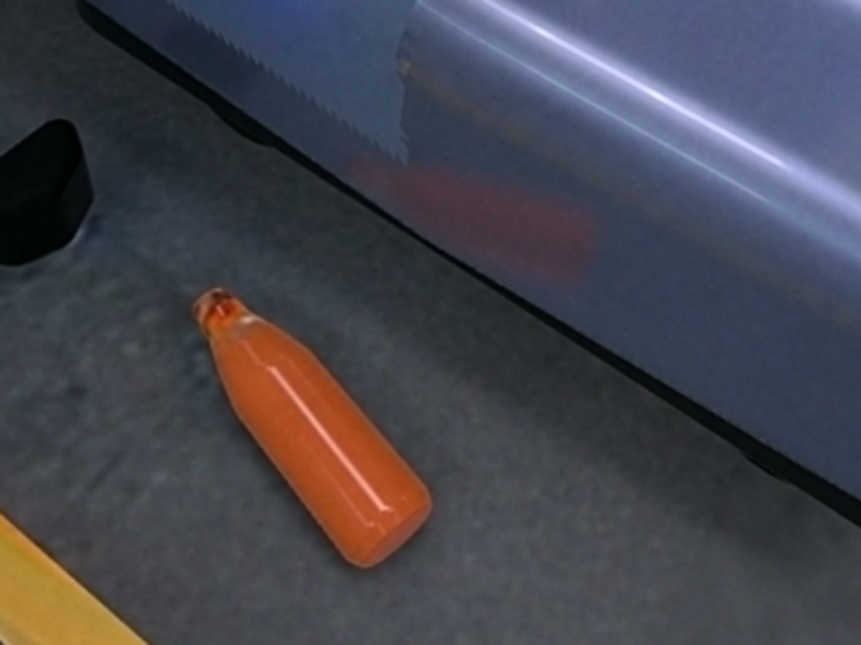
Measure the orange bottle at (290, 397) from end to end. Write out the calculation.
Physical span ≈ 20.7 cm
Opposite edges: (210, 292), (401, 543)
Span in the image = sqrt((401 - 210)^2 + (543 - 292)^2) = 315 px
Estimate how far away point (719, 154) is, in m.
0.46
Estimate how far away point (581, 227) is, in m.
0.51
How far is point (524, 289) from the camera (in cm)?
57.9
